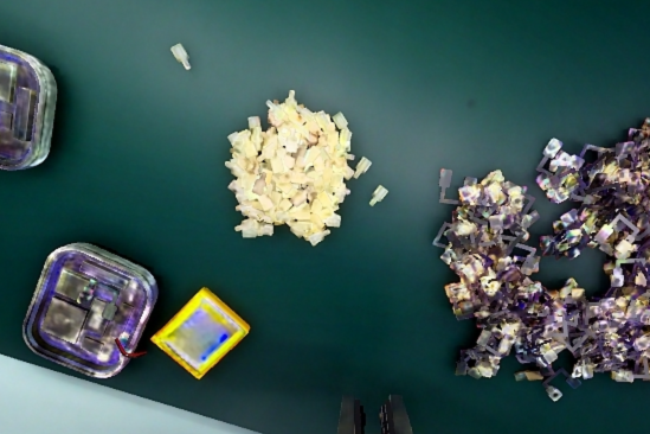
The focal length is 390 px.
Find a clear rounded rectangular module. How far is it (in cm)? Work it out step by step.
Pixel: (90, 342)
Opposite edges: (35, 290), (143, 329)
Apparent size = sqrt((143 - 35)**2 + (329 - 290)**2) = 115 px
Physical size ~ 4.2 cm
Depth = focal length * physical size / apparent size = 390 * 4.2 / 115 = 14.2 cm
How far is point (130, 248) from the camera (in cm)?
15.7
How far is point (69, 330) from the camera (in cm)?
15.6
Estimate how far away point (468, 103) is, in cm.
14.8
